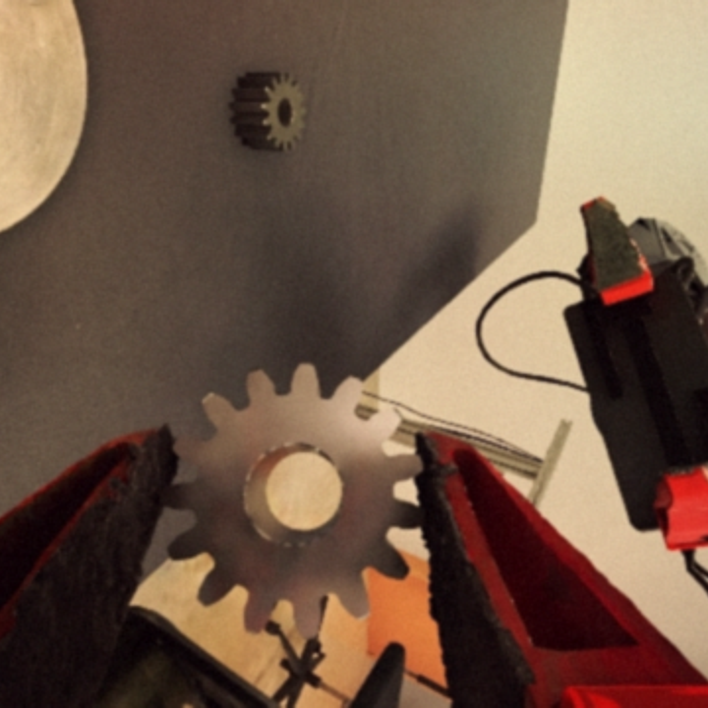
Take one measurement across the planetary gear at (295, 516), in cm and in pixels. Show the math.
Physical span ~ 3.7 cm
Endpoints: (281, 395), (311, 639)
Apparent span = sqrt((311 - 281)**2 + (639 - 395)**2) = 246 px
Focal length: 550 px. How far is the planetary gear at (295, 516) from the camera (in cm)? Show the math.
Depth = focal length * physical span / apparent span = 550 * 3.7 / 246 = 8.3 cm
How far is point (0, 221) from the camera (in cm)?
21.5
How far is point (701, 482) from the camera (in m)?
0.15
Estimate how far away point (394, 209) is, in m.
0.53
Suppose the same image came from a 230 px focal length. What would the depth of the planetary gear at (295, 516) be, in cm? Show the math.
Depth = focal length * physical span / apparent span = 230 * 3.7 / 246 = 3.5 cm
